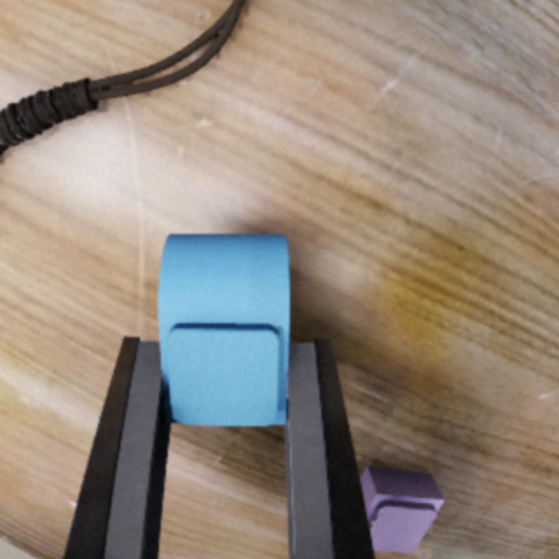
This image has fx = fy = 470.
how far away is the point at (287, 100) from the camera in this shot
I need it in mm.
About 147 mm

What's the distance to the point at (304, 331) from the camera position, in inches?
About 6.6 in

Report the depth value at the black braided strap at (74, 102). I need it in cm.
About 13.2 cm

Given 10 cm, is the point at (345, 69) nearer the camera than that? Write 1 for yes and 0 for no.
0

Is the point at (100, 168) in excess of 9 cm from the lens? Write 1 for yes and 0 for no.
1

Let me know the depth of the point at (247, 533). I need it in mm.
About 195 mm

